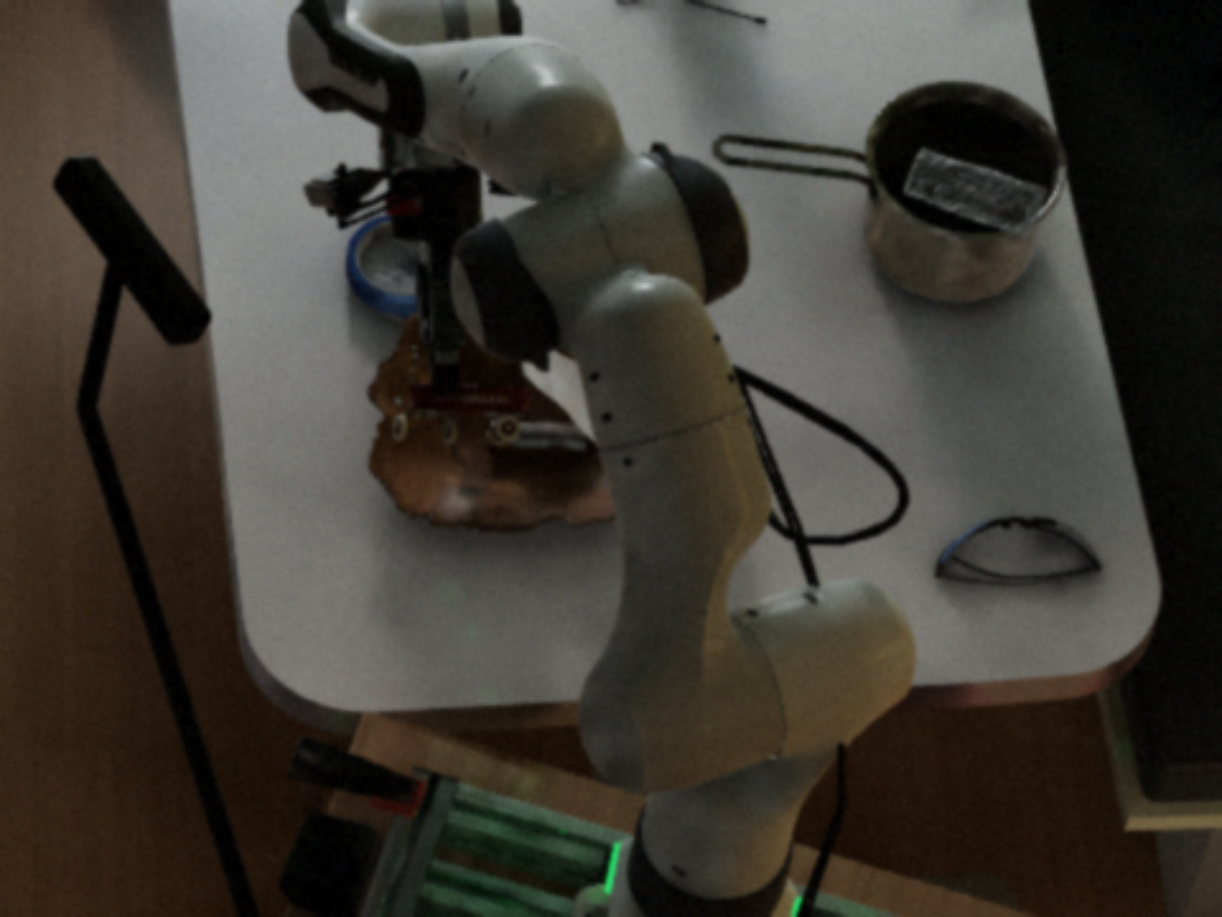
Prompt: Could you tell me whether the sunglasses at column 1050, row 526 would fit into a gap 10 cm wide? Answer yes or no.
Response: yes

Prompt: Straight-line distance, the silver metal pot at column 961, row 261 to the blue round ring at column 362, row 238?
Response: 50 cm

Prompt: Estimate how far from the lens the sunglasses at column 1050, row 526 is.
Response: 459 cm

Prompt: How long do you think the sunglasses at column 1050, row 526 is?
Response: 13 cm

